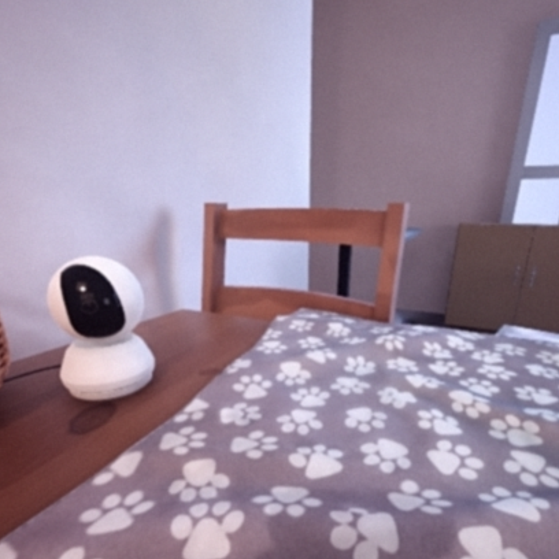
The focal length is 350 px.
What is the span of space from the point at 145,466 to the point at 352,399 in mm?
157

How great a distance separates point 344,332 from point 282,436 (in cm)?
21.3

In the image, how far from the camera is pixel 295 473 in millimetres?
182

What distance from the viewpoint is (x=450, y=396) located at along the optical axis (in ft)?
0.838

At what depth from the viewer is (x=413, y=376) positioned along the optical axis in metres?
0.292

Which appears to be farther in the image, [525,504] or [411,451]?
[411,451]

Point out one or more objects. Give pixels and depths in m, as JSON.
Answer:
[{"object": "chair", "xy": [306, 221], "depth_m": 0.561}]

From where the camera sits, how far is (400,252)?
47.1cm

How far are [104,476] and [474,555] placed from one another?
19.6 centimetres

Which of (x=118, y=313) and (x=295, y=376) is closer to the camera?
(x=118, y=313)

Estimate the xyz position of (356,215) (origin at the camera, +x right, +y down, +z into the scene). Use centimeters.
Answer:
(11.5, -8.2, 51.1)

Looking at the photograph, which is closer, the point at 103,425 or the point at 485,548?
the point at 485,548

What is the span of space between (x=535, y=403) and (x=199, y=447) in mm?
259

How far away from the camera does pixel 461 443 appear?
202 mm

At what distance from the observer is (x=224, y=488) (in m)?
0.175

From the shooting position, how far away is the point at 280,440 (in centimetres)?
21.4

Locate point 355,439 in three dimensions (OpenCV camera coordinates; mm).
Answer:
(52, 110, 214)

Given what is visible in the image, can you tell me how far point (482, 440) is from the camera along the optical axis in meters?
0.206
